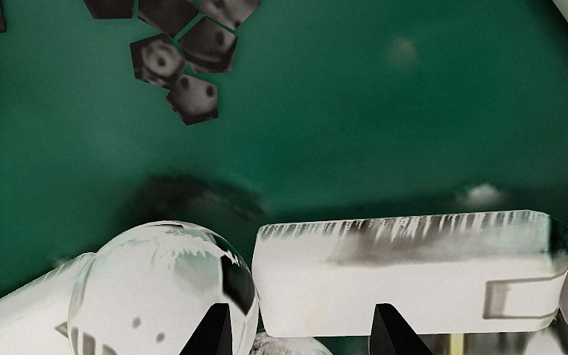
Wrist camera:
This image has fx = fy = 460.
How far does the hand have to reach forward to get level with point (377, 235) in cm? Just the number. 6.5
Are you pointing at point (163, 351) closely enough that the miss is under 3 centimeters? Write 1 for yes and 0 for no. 0
How deep is point (163, 351) relative to the fingertips, in the gripper's pointing direction in cm? Just the number. 2.0
Looking down the gripper's axis, how far ahead of the tips is point (445, 254) in cm? Just the number. 5.3
